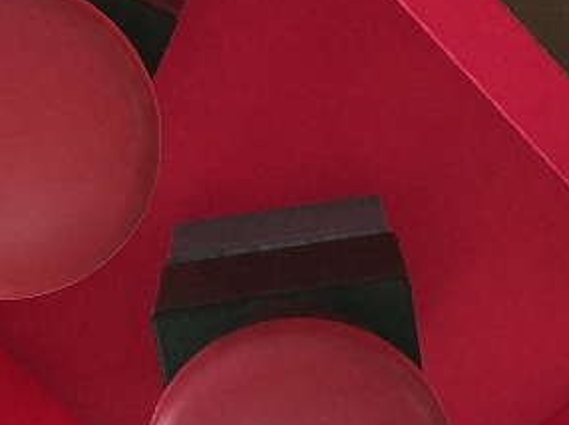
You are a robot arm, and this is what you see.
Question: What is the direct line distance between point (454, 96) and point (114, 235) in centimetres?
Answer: 8.6

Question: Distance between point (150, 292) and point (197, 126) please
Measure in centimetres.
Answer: 3.0

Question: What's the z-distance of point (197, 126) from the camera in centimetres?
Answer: 25.1

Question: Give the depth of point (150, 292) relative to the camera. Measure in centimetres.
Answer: 25.9

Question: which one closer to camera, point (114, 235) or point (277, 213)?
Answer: point (114, 235)

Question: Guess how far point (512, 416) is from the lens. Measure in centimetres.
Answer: 26.6

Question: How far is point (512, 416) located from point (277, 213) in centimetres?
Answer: 5.6

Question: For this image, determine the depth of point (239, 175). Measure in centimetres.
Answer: 25.3

